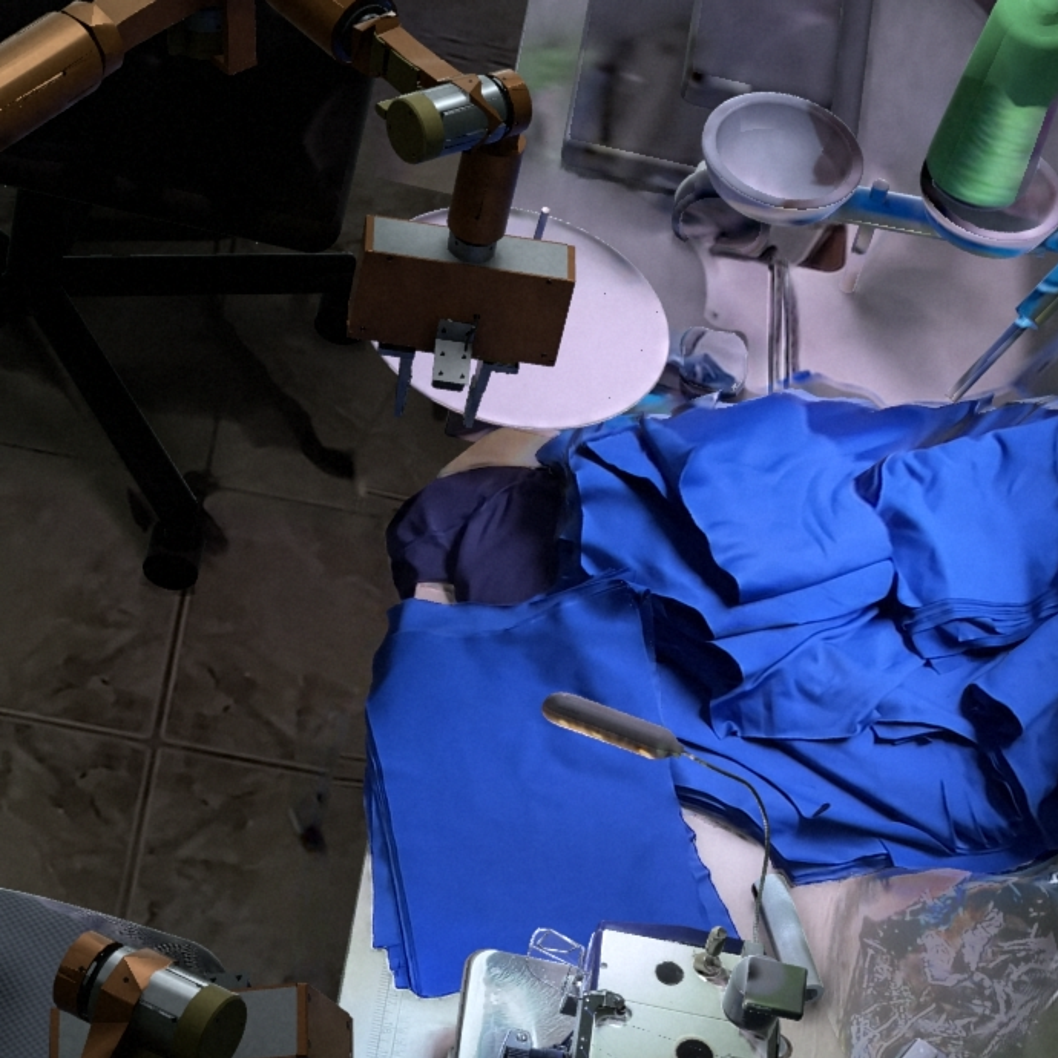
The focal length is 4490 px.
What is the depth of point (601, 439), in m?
3.52
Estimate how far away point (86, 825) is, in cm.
426.0
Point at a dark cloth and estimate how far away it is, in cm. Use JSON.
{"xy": [506, 523], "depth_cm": 351.7}
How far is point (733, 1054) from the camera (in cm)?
294.8
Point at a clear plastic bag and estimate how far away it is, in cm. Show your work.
Location: (962, 966)
Endpoints: (822, 1000), (1023, 1036)
Size in pixels = √((1023 - 822)² + (1036 - 1000)²) = 204 px
True size ≈ 15.3 cm
Distance = focal length · true size / size in pixels = 4490 · 15.3 / 204 = 336.8 cm
